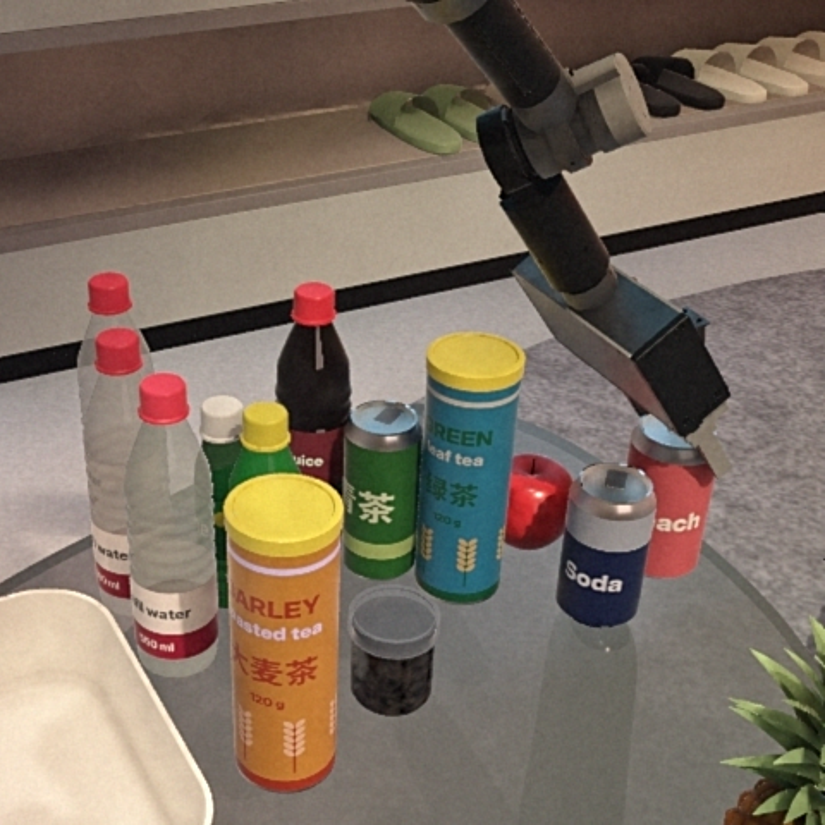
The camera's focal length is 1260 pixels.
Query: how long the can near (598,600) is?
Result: 12.1cm
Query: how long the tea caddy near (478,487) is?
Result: 20.7cm
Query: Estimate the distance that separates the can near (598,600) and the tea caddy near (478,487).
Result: 12.1cm
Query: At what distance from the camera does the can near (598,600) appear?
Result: 90.5cm
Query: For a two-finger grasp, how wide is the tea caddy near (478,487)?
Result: 6.4cm
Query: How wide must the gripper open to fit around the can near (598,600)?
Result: 5.9cm
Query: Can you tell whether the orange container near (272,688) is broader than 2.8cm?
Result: yes
